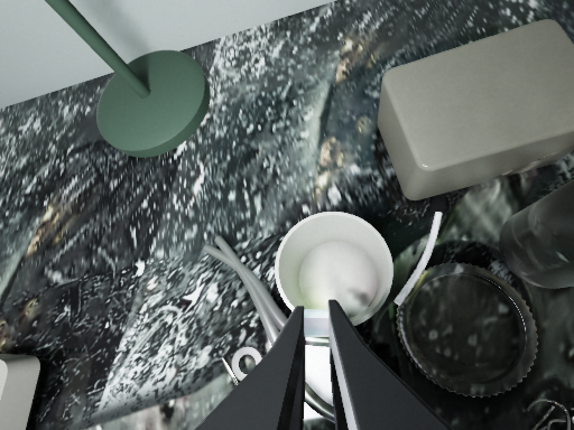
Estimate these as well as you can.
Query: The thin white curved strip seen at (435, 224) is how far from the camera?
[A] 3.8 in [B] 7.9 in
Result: [B]
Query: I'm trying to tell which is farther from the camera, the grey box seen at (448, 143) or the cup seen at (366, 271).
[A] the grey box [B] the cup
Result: [B]
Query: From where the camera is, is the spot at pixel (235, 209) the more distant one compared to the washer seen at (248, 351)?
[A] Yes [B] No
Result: [A]
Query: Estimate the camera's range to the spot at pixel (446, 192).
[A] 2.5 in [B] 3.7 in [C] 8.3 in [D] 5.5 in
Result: [C]
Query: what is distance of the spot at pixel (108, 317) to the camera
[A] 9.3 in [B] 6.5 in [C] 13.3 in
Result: [A]
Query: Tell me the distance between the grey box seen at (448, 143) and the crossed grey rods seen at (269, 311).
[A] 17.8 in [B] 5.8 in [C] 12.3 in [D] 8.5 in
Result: [B]
